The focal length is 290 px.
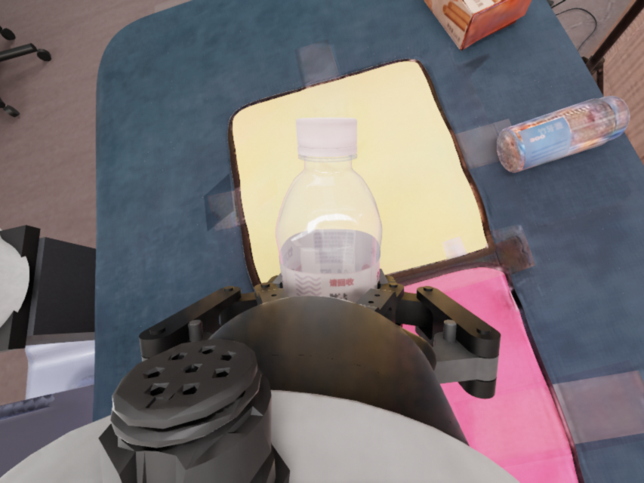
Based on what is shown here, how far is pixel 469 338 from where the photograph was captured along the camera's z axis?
104 mm

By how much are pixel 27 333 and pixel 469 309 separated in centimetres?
57.3

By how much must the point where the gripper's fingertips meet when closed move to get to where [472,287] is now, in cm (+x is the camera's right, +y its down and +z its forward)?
(16.1, 2.2, 10.2)

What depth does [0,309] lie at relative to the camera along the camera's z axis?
411 mm

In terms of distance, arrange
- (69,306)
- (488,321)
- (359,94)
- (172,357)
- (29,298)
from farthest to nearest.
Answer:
1. (69,306)
2. (29,298)
3. (359,94)
4. (488,321)
5. (172,357)

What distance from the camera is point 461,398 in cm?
28.5

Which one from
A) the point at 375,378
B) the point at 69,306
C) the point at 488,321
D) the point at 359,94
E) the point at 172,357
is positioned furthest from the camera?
the point at 69,306

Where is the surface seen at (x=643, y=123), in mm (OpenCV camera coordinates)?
(1036, -380, 833)

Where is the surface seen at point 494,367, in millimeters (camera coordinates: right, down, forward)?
(65, 47, 101)

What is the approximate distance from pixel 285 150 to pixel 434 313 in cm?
33.4

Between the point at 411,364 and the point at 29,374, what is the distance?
114.3 cm

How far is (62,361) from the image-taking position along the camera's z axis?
82.0cm

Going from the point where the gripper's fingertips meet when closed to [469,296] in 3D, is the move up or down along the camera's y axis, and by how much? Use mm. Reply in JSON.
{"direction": "down", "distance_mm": 31}

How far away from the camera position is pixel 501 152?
327 millimetres

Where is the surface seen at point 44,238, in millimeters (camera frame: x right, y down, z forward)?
(-404, -4, 466)

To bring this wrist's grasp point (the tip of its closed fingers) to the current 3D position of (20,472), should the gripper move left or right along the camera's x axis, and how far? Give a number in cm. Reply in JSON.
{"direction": "left", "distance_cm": 3.8}

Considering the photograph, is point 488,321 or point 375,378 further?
point 488,321

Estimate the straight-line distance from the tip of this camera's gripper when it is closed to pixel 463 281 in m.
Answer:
0.186

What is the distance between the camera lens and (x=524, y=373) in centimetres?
27.7

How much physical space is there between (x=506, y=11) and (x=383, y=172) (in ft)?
0.860

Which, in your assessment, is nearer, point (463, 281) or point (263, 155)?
point (463, 281)

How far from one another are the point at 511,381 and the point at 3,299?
0.619 metres

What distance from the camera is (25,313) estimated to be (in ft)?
1.418

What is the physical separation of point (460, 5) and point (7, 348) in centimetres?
72.7

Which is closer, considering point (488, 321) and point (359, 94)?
point (488, 321)

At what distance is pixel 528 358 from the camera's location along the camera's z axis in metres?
0.279

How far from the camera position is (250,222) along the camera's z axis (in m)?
0.391
